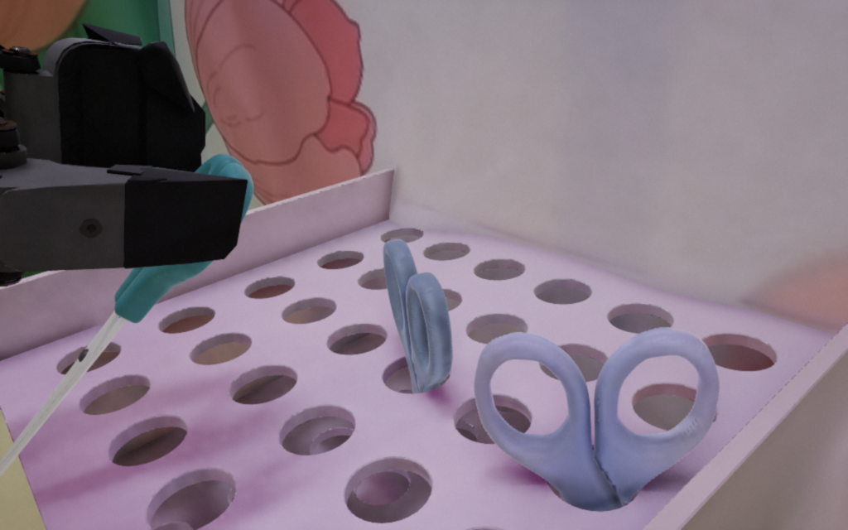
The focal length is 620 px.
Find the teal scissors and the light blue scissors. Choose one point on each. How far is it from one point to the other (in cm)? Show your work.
Teal scissors: pixel (128, 305), depth: about 17.7 cm
Light blue scissors: pixel (566, 463), depth: about 17.1 cm
Offset across the image: about 13.1 cm
Depth offset = 17.7 - 17.1 = 0.6 cm
Total distance = sqrt(offset across the image^2 + depth offset^2) = sqrt(13.1^2 + 0.6^2) = 13.1 cm
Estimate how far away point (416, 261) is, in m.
0.331
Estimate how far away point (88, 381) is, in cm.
25.2
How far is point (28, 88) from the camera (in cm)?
17.8
